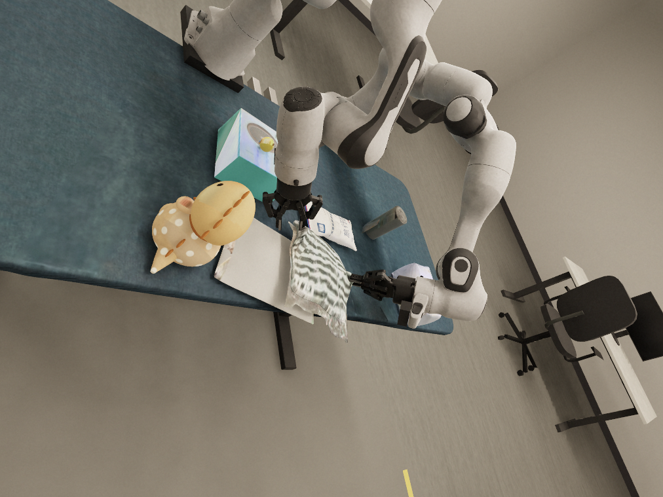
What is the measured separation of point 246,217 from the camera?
75.9 cm

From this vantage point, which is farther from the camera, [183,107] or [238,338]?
[238,338]

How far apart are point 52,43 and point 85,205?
1.174 ft

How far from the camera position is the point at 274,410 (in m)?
1.778

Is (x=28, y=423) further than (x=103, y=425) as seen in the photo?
No

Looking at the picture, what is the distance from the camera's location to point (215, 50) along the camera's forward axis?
1.112 meters

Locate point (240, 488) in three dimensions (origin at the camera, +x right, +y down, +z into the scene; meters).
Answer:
(-0.318, 0.844, 1.520)

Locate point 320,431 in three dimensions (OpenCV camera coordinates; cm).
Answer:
(-5.0, 80.7, 191.2)

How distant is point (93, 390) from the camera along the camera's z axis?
130.9 centimetres

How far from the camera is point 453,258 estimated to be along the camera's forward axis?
3.496 feet

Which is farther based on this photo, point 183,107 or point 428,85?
point 428,85

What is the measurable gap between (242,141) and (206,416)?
103.8cm

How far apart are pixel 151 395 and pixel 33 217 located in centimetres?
94.6

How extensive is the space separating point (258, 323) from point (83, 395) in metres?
0.765

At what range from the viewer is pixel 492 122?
45.45 inches

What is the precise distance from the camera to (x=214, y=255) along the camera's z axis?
817mm

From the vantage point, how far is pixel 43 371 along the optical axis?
1.234 metres
